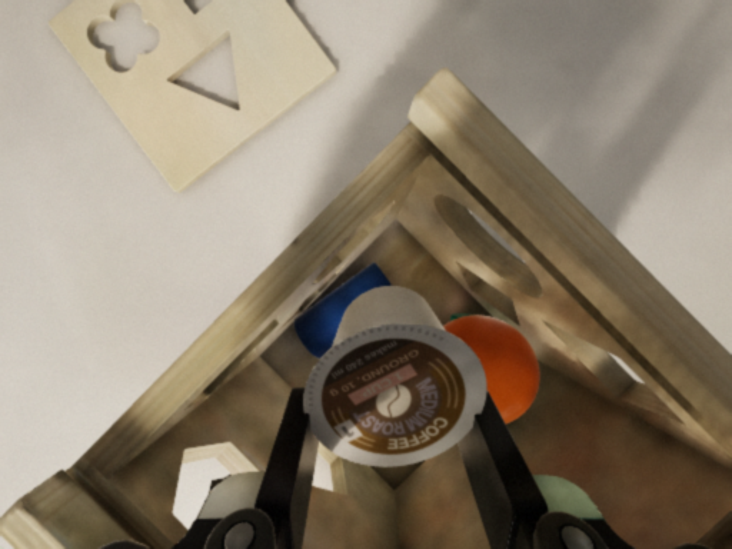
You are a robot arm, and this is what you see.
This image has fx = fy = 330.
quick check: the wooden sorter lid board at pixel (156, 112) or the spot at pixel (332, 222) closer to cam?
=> Out of the wooden sorter lid board at pixel (156, 112) and the spot at pixel (332, 222), closest to the camera is the spot at pixel (332, 222).
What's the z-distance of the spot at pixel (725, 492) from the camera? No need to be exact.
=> The distance from the camera to the spot at pixel (725, 492) is 9 centimetres.
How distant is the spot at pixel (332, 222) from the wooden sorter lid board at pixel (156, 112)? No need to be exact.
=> Measured in 3D, the distance from the wooden sorter lid board at pixel (156, 112) to the spot at pixel (332, 222) is 19 centimetres.
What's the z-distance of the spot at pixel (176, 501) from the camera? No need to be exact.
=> From the lens, the spot at pixel (176, 501) is about 22 centimetres away.
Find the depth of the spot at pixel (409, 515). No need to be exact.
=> The photo places the spot at pixel (409, 515) at a depth of 18 centimetres.
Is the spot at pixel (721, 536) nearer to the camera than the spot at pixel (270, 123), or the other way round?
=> Of the spot at pixel (270, 123) and the spot at pixel (721, 536), the camera is closer to the spot at pixel (721, 536).
